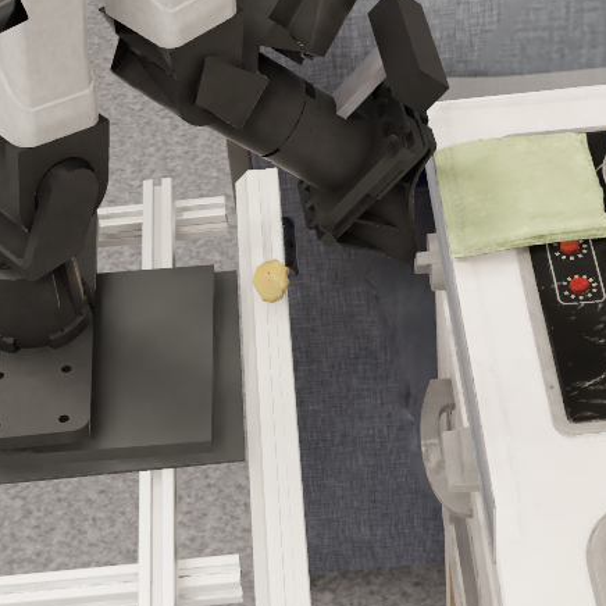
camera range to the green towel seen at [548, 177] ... 1.14 metres
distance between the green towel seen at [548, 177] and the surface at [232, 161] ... 0.31 metres
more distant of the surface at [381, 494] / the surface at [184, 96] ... the surface at [381, 494]
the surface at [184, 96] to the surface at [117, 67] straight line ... 0.06 metres
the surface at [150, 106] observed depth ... 2.32 metres
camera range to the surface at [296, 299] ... 1.47 metres
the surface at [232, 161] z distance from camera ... 1.36 metres
